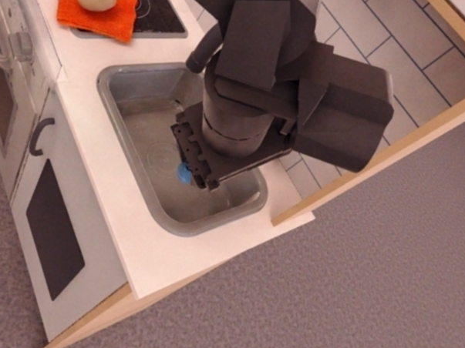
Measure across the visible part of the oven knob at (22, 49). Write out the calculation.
Physical size ~ 4.2 cm
Edges: (18, 31), (25, 61)
Size in the image = sqrt((25 - 18)**2 + (61 - 31)**2) = 31 px
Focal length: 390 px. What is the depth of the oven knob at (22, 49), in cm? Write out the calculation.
Depth = focal length * physical size / size in the image = 390 * 4.2 / 31 = 52.8 cm
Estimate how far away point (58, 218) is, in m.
0.548
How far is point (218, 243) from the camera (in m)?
0.445
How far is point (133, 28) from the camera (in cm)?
58.1
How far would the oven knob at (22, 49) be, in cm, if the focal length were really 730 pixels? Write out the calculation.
Depth = focal length * physical size / size in the image = 730 * 4.2 / 31 = 98.9 cm
